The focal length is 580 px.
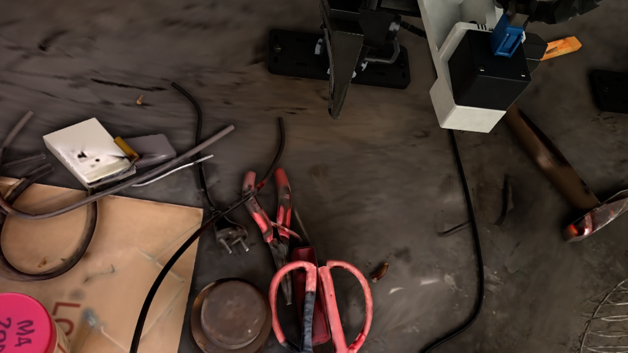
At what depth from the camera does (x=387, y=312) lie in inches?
26.17

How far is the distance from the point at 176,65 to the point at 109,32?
0.10m

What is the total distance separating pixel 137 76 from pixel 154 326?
315mm

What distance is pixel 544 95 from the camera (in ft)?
2.84

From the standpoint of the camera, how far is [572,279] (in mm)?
737

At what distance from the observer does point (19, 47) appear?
711 millimetres

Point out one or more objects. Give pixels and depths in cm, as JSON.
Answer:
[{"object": "looped cable", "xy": [63, 270], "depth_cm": 59.8}, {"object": "rusty weight", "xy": [245, 309], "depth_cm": 56.2}, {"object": "black cable", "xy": [465, 184], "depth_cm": 75.8}, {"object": "hammer", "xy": [587, 204], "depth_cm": 76.7}, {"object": "red handled pliers", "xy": [258, 214], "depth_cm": 66.6}, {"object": "grey cable", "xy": [227, 129], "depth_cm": 71.1}]

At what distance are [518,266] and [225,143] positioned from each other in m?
0.40

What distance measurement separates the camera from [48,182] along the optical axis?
2.118 ft

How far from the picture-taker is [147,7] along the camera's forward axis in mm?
779

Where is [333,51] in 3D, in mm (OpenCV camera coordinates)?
(12, -75, 347)

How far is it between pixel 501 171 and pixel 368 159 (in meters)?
0.19

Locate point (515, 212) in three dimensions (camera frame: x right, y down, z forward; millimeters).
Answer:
(266, 48, 762)

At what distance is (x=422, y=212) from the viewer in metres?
0.73

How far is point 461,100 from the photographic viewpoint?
0.29 metres

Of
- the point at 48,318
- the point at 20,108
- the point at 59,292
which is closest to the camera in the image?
the point at 48,318

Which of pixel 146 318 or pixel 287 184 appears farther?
pixel 287 184

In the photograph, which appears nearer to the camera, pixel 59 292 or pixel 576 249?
pixel 59 292
